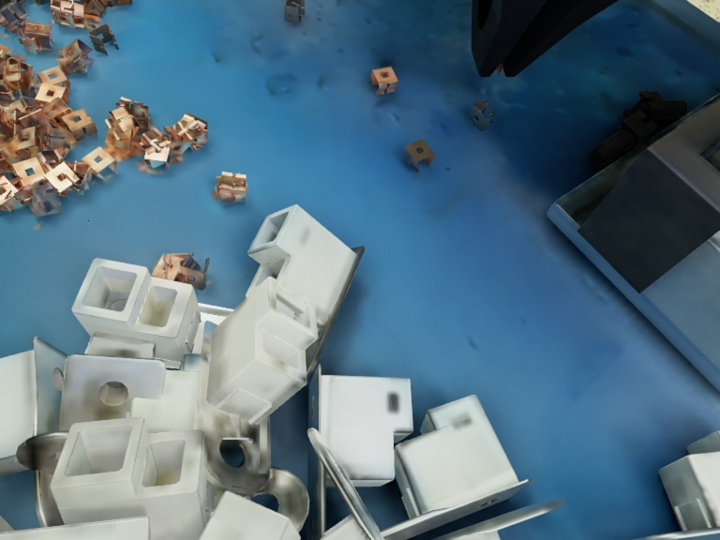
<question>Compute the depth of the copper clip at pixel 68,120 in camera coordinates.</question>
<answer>About 17.5 centimeters.</answer>
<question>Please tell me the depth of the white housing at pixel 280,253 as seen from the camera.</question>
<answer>About 13.9 centimeters.</answer>
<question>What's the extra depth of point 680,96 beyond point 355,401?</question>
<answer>About 8.1 centimeters.</answer>
